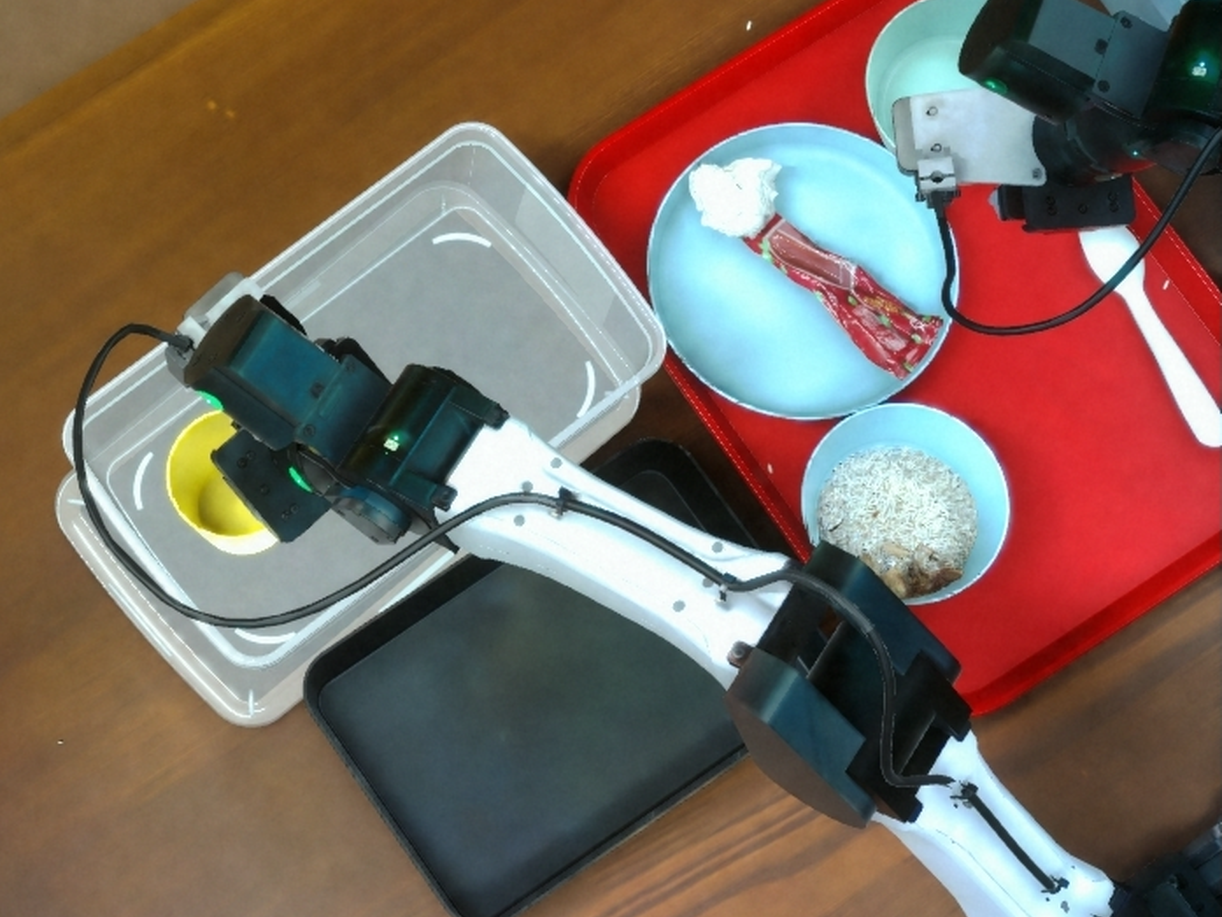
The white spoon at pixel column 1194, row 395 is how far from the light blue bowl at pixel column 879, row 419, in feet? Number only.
0.6
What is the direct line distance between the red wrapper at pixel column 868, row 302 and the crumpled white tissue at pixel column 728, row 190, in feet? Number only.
0.4
